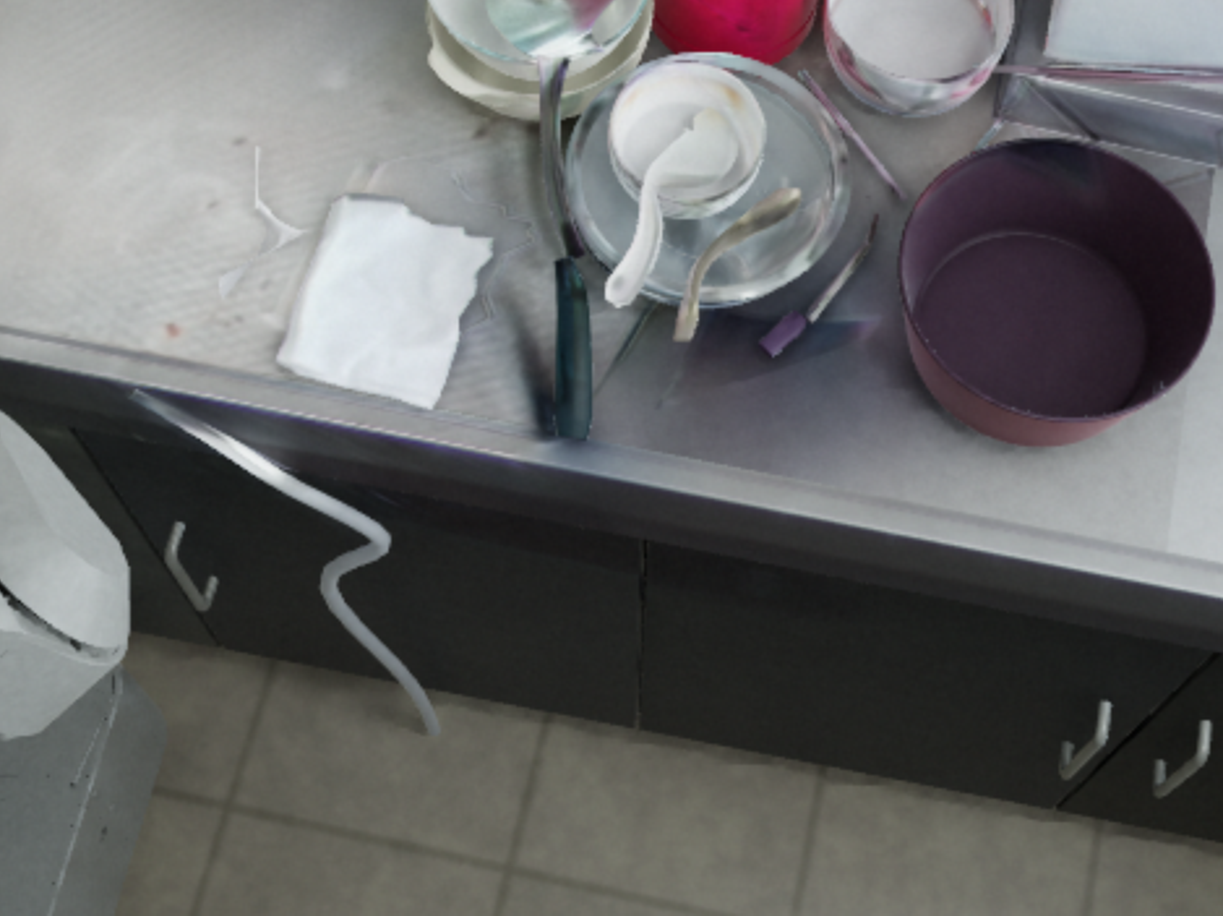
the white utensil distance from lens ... 1.28 meters
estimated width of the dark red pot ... 0.21 meters
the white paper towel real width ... 0.11 meters
